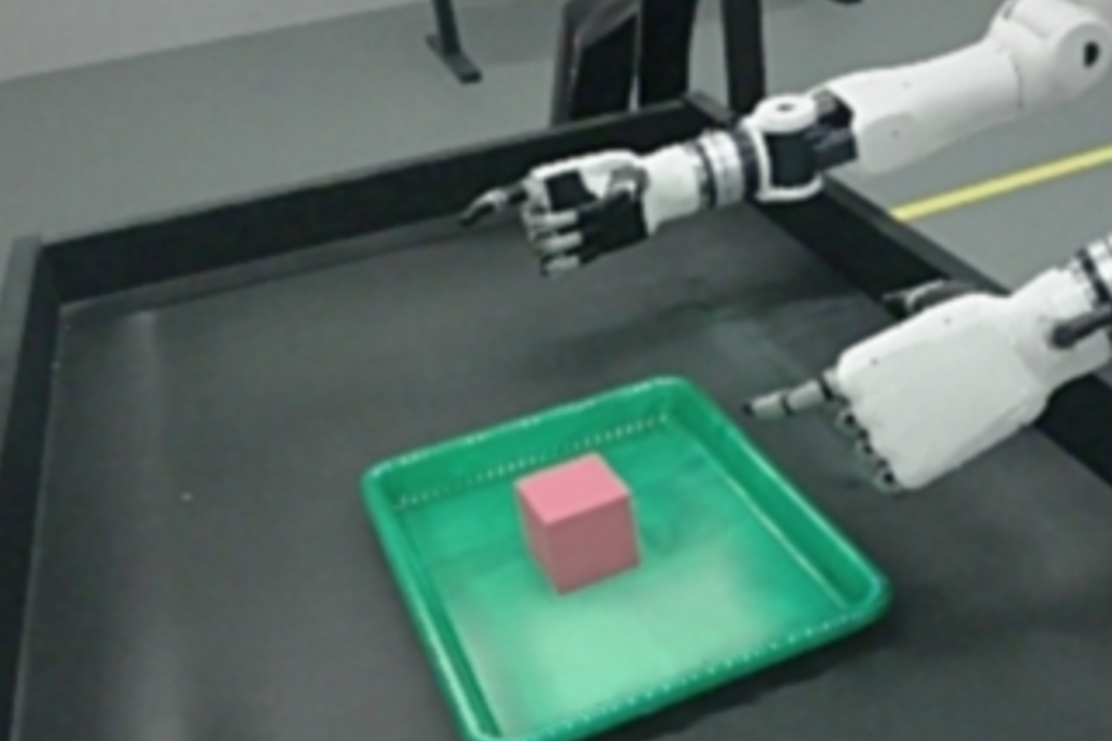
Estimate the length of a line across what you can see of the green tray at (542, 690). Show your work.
Physical span: about 26.0 cm
Edge pixels: (419, 626), (789, 480)
Span in pixels = sqrt((789 - 419)^2 + (626 - 480)^2) = 398 px
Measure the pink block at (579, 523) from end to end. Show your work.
Physical span: about 7.9 cm
Edge pixels: (560, 467), (600, 581)
Span in pixels = sqrt((600 - 560)^2 + (581 - 467)^2) = 121 px
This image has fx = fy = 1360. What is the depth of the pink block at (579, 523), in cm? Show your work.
Depth = focal length * physical span / span in pixels = 1360 * 7.9 / 121 = 88.8 cm
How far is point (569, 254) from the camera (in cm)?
111.2
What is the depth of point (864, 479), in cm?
96.6
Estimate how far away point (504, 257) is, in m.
1.398
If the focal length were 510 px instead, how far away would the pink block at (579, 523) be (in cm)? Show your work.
Depth = focal length * physical span / span in pixels = 510 * 7.9 / 121 = 33.3 cm
